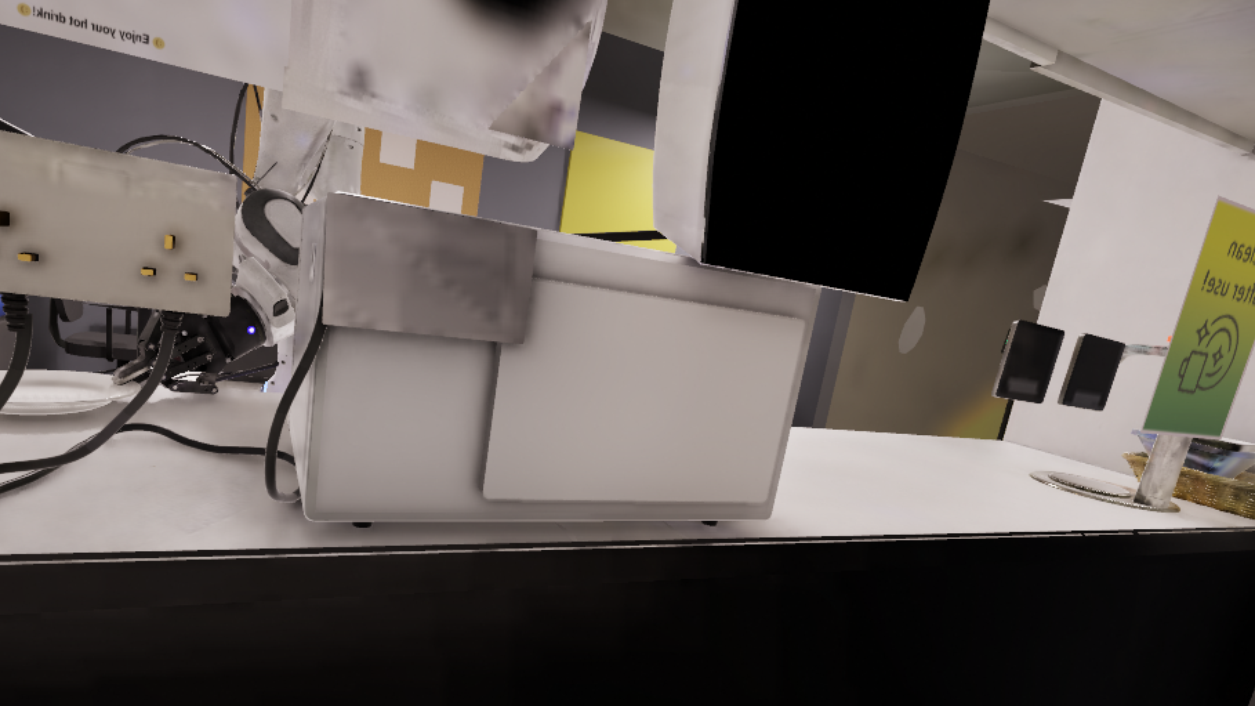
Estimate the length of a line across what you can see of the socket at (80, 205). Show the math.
Physical size ≈ 8.6 cm
Edges: (70, 299), (87, 146)
Size in pixels = √((87 - 70)² + (299 - 146)²) = 154 px
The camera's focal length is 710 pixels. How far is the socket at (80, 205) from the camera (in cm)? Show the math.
Depth = focal length × physical size / size in pixels = 710 × 8.6 / 154 = 39.6 cm
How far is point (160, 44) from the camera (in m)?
0.400
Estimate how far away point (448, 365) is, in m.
0.538
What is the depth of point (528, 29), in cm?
47.9
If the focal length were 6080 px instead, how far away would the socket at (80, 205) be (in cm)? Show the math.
Depth = focal length × physical size / size in pixels = 6080 × 8.6 / 154 = 339.5 cm
